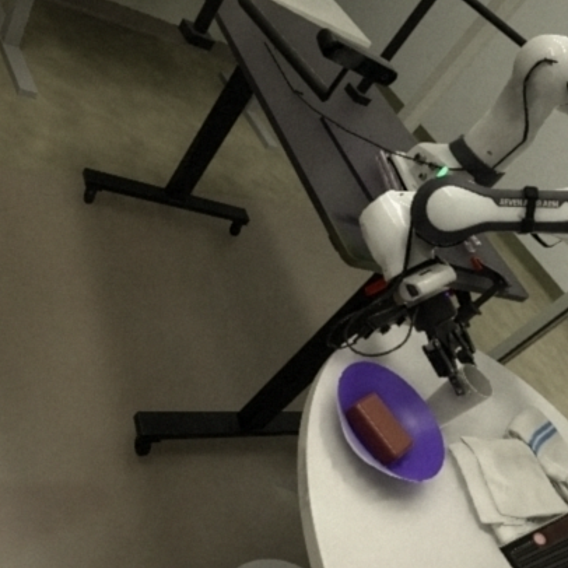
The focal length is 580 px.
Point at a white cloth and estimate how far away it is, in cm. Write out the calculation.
Position in the image: (493, 465)
Opposite edges: (491, 438), (527, 521)
Size in pixels = √((527 − 491)² + (521 − 438)²) = 90 px
Actual size ≈ 14.7 cm
Depth = focal length × actual size / size in pixels = 580 × 14.7 / 90 = 94.7 cm
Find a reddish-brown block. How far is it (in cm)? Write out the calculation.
Position in the image: (382, 435)
Opposite edges: (358, 400), (399, 456)
Size in pixels = √((399 − 358)² + (456 − 400)²) = 69 px
Actual size ≈ 9.8 cm
Depth = focal length × actual size / size in pixels = 580 × 9.8 / 69 = 82.4 cm
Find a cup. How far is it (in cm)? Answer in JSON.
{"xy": [441, 396], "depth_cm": 95.9}
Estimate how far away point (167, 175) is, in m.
2.440
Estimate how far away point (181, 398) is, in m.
1.716
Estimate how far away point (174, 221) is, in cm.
225.6
